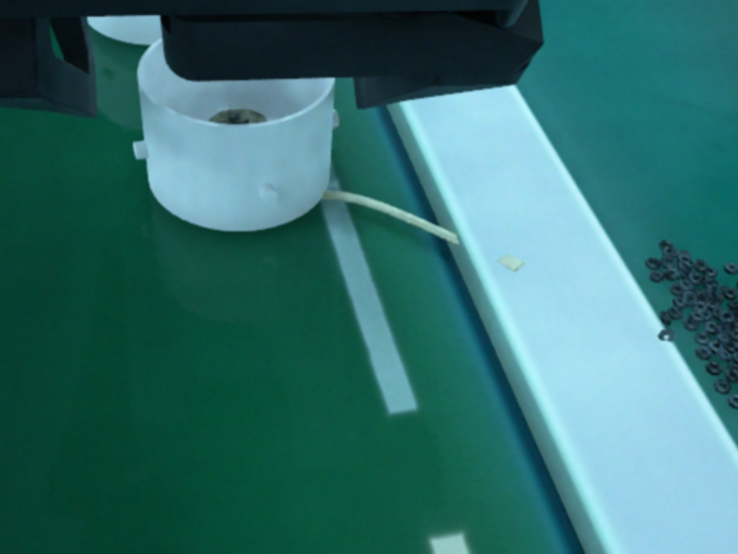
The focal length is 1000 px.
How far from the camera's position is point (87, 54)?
246 millimetres

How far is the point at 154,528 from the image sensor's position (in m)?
0.20

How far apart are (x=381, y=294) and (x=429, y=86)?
0.07 meters

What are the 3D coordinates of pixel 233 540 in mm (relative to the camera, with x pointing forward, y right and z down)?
(197, -27, 52)

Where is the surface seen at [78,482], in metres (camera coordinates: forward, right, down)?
(0.204, -0.059, 0.042)

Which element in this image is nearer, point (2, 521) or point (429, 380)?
point (2, 521)

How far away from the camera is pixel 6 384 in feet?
0.72

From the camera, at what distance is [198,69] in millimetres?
181

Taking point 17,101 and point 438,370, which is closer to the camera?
point 17,101

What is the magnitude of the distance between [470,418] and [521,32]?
8.6 cm

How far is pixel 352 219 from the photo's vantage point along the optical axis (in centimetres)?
26.9

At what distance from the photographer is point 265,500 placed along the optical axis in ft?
0.67

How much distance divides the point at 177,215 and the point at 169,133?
1.02 inches

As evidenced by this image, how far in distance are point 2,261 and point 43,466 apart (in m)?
0.07

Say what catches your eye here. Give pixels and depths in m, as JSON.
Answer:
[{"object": "white fan housing", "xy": [261, 183], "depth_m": 0.251}]

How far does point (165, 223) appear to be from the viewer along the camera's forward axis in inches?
10.34

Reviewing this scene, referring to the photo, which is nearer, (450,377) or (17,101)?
(17,101)

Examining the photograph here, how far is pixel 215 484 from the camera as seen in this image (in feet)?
0.68
